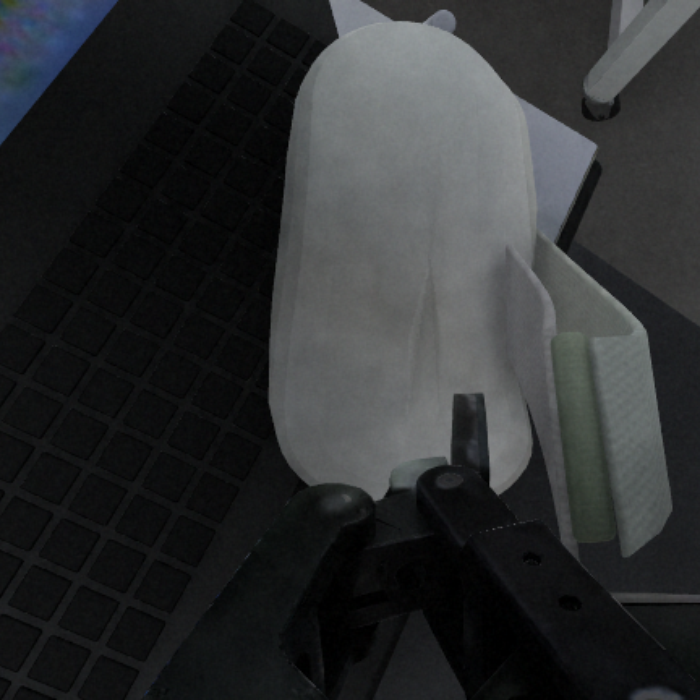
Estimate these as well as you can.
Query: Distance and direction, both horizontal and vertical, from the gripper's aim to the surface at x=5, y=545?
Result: Shift 20.1cm to the left and 8.7cm down.
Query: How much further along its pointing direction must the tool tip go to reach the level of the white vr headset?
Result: 8.3cm from the fingertips.
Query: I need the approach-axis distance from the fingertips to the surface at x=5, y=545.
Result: 7.3cm more.
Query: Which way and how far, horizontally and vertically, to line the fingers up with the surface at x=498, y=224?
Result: Jog 1.8cm to the left and 2.6cm up.
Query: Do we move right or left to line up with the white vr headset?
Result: For the white vr headset, it's left.
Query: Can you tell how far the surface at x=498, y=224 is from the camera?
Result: Roughly 27.1cm from the viewpoint.
